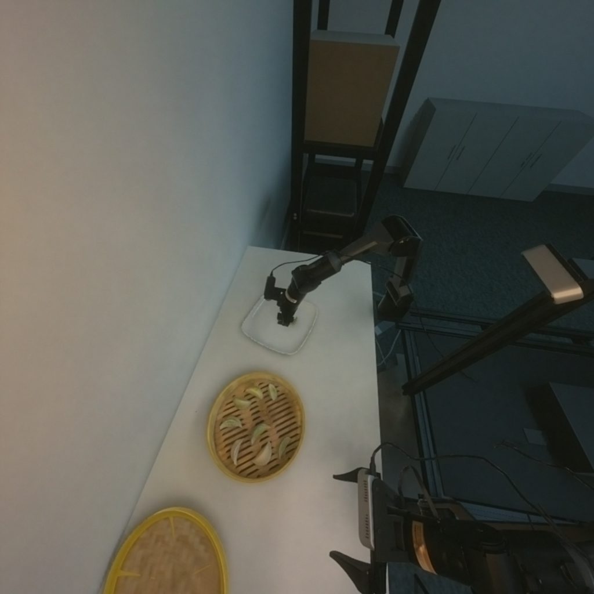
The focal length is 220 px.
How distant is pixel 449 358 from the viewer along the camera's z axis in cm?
53.2

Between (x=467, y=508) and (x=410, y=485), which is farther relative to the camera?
(x=410, y=485)

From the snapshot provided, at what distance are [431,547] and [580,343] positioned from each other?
1116 mm

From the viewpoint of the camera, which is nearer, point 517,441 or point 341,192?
point 517,441

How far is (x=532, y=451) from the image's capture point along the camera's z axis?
655 millimetres

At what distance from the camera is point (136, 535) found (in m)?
0.485

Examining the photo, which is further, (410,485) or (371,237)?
(410,485)

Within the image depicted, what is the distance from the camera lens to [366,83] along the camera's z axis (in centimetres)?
111.8

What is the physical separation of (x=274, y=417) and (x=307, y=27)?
154.0 cm

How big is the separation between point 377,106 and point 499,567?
1.616 metres

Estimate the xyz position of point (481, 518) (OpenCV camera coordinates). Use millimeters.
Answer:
(448, 539, 547)

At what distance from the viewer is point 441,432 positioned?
0.674 m

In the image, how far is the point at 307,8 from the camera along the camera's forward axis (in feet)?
3.037

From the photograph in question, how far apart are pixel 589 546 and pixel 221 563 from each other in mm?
580

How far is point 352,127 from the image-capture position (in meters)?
1.266

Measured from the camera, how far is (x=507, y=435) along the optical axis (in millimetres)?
675

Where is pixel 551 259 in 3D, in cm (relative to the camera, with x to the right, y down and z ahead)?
(32.9, -4.8, 29.0)

